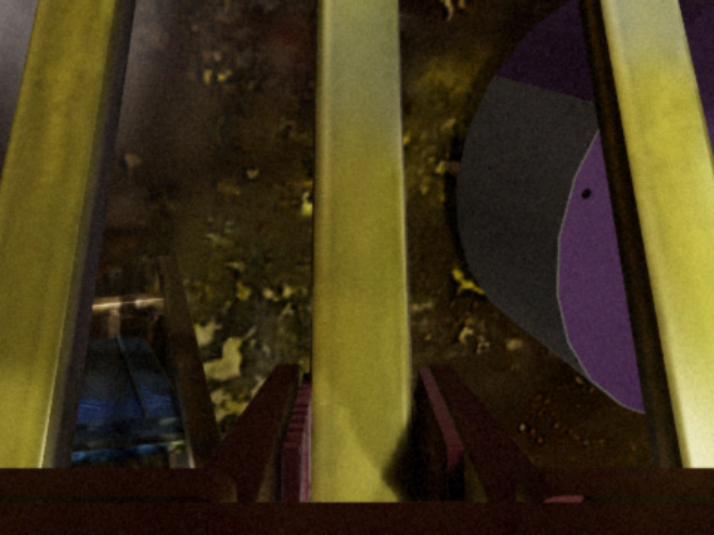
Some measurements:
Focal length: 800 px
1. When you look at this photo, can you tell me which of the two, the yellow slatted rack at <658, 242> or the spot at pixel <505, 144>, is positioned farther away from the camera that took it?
the spot at pixel <505, 144>
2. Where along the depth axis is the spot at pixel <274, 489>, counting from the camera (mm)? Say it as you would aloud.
ninety-six millimetres
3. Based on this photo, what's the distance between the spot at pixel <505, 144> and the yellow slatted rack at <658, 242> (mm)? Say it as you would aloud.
eight hundred eighty-five millimetres
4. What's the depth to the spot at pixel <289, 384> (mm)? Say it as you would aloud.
one hundred twenty-four millimetres
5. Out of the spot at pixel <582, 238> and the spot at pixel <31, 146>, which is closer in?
the spot at pixel <31, 146>
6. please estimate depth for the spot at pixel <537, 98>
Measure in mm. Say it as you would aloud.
nine hundred seventy millimetres
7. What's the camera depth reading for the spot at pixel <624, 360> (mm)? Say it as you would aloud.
nine hundred ninety-four millimetres
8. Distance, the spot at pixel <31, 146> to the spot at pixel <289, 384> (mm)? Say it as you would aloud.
sixty-seven millimetres
